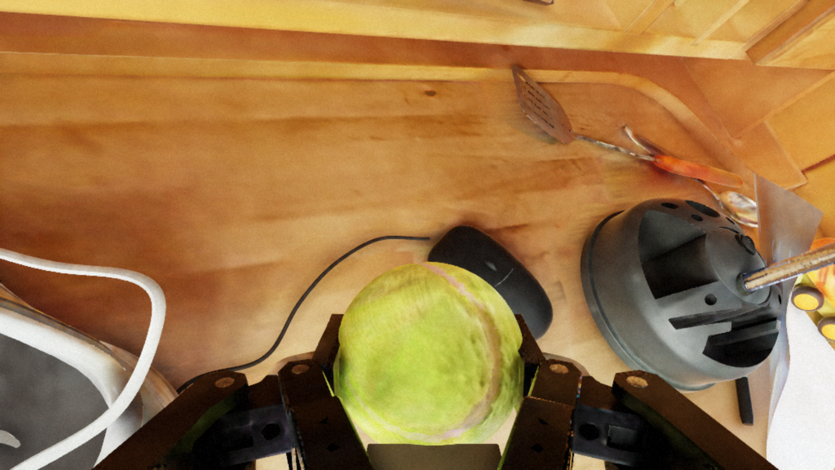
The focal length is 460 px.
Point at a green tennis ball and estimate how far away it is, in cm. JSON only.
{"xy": [453, 330], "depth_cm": 12.9}
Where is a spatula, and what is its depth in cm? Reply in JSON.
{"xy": [691, 168], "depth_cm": 51.7}
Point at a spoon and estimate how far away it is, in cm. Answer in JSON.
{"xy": [744, 212], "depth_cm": 54.8}
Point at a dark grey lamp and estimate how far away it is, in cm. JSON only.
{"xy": [717, 318], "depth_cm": 37.7}
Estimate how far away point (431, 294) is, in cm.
13.5
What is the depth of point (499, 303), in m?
0.144
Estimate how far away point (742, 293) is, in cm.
34.8
